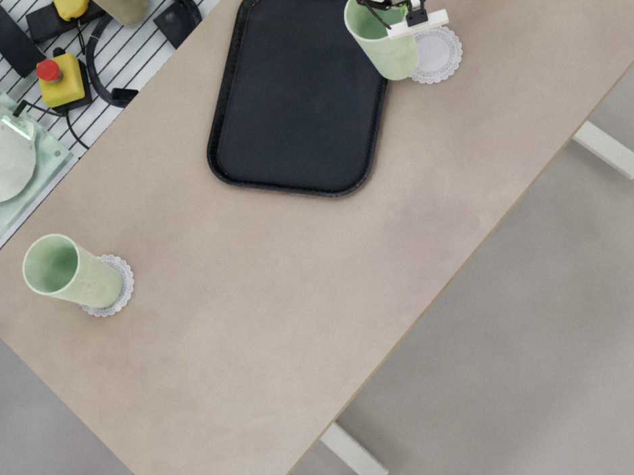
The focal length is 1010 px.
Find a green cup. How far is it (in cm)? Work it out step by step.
Pixel: (75, 279)
Opposite edges: (66, 299), (79, 245)
Span in the image = √((79 - 66)² + (299 - 245)²) = 56 px
True span ≈ 8.3 cm
Depth = focal length · true span / span in the image = 1010 · 8.3 / 56 = 149.7 cm
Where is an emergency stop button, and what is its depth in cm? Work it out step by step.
Pixel: (67, 73)
Opposite edges: (55, 48), (70, 110)
Span in the image = √((70 - 55)² + (110 - 48)²) = 64 px
True span ≈ 11.7 cm
Depth = focal length · true span / span in the image = 1010 · 11.7 / 64 = 184.6 cm
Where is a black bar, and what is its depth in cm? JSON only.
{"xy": [2, 35], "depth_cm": 188.5}
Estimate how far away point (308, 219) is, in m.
1.528
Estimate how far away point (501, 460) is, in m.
2.250
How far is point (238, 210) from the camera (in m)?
1.556
